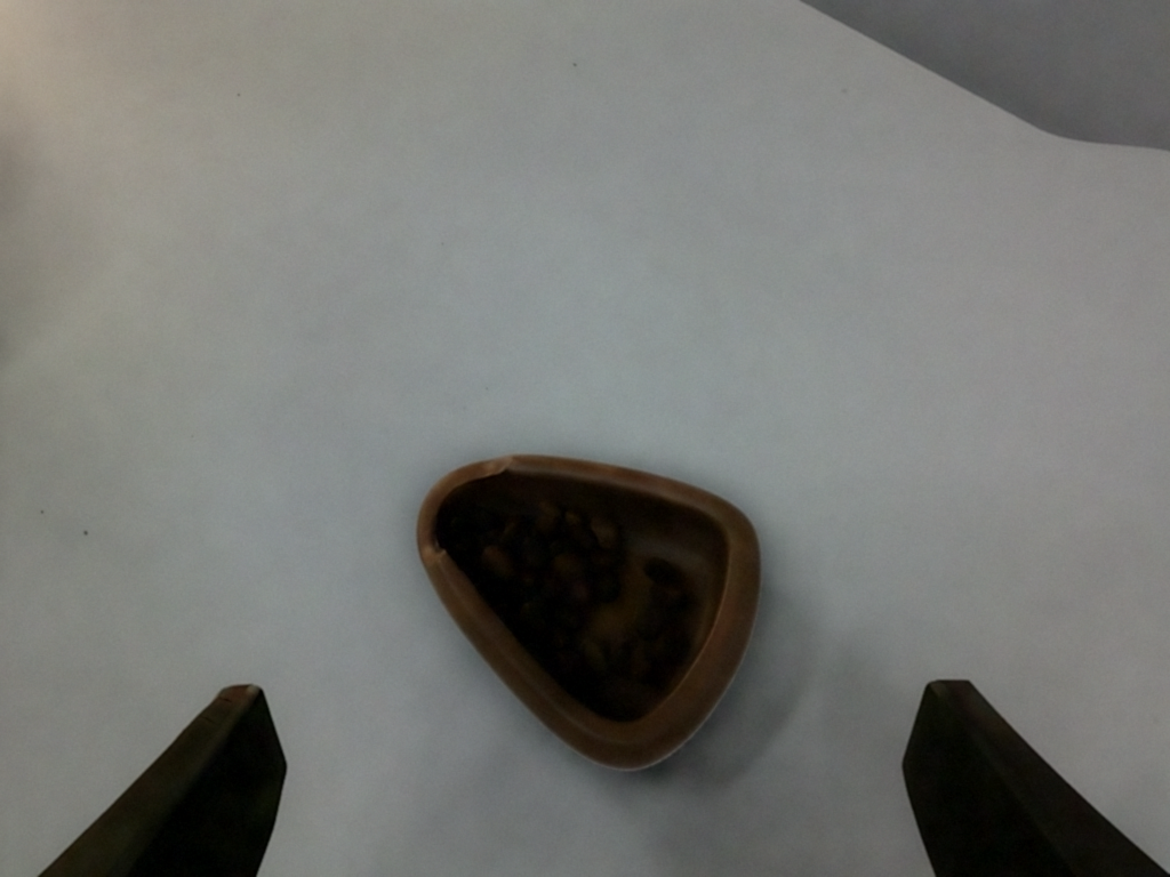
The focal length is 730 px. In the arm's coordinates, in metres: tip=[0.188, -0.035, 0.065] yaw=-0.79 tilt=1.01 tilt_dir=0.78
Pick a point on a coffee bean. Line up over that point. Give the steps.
Coffee bean: at (667, 644)
Spot straight below the gripper: (592, 757)
Gap right in the image ~ 0.020 m
Gap up in the image ~ 0.029 m
Image right, in the arm's axes = (cos(yaw), sin(yaw)) = (cos(-0.79), sin(-0.79)) = (0.704, -0.710)
Image up, in the arm's axes = (-sin(yaw), cos(yaw)) = (0.710, 0.704)
Move = gap right * image right + gap up * image up = 0.020 * (0.704, -0.710) + 0.029 * (0.710, 0.704) = (0.035, 0.006) m
Target = tip + move = (0.188, -0.035) + (0.035, 0.006) = (0.223, -0.029) m
Length of the move = sqrt(0.035**2 + 0.006**2) = 0.036 m
Lined up before the move (within 0.02 m)? 0.036 >= 0.02, so no
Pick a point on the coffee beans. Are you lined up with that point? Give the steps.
Coffee beans: at (666, 596)
Spot straight below the gripper: (592, 757)
Gap right in the image ~ 0.021 m
Gap up in the image ~ 0.043 m
Image right, in the arm's axes = (cos(yaw), sin(yaw)) = (cos(-0.79), sin(-0.79)) = (0.704, -0.710)
Image up, in the arm's axes = (-sin(yaw), cos(yaw)) = (0.710, 0.704)
Move = gap right * image right + gap up * image up = 0.021 * (0.704, -0.710) + 0.043 * (0.710, 0.704) = (0.045, 0.015) m
Target = tip + move = (0.188, -0.035) + (0.045, 0.015) = (0.233, -0.020) m
Length of the move = sqrt(0.045**2 + 0.015**2) = 0.047 m
Lined up (within 0.02 m)? 0.047 >= 0.02, so no
